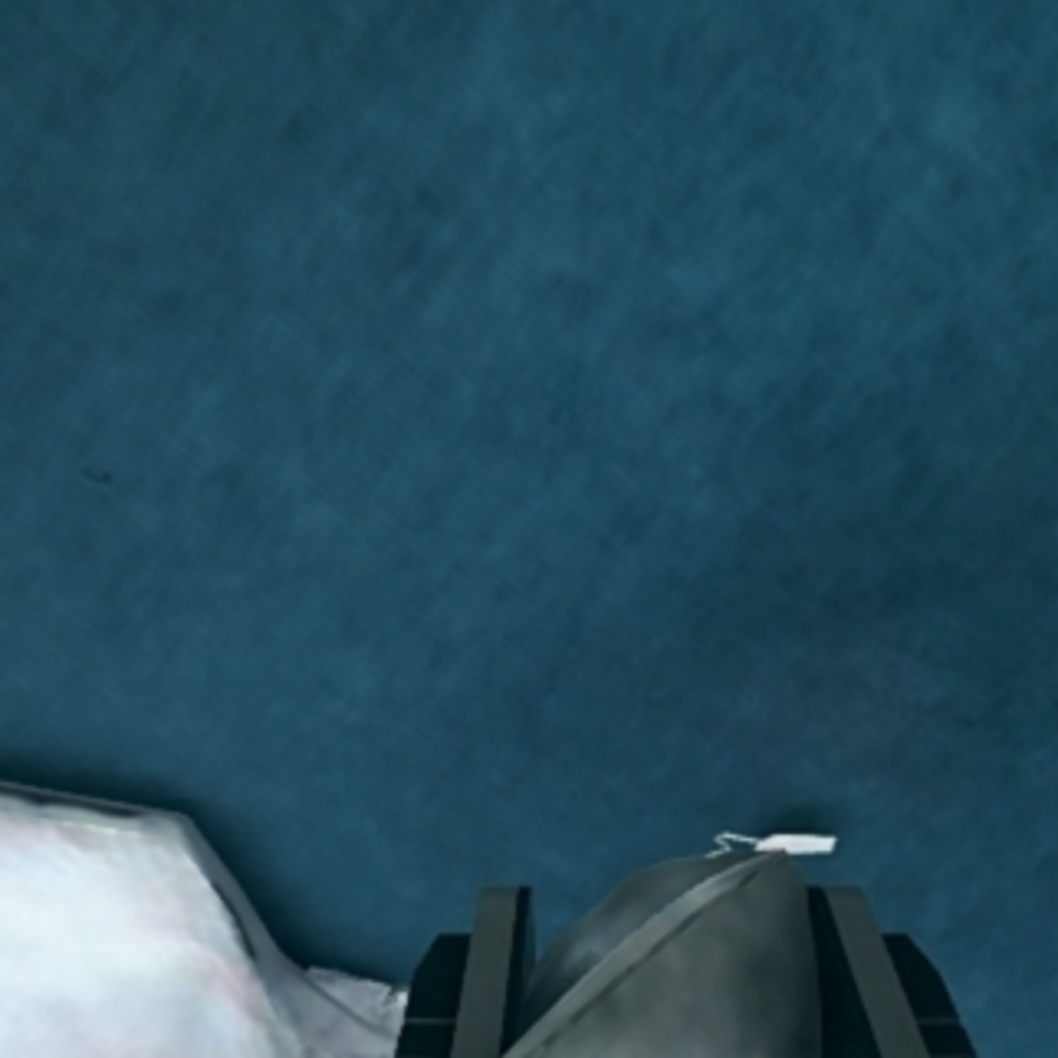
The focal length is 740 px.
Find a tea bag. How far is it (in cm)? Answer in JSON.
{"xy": [645, 1046], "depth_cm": 8.0}
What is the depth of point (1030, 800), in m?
0.213
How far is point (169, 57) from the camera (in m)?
0.144
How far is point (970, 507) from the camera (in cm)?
17.9
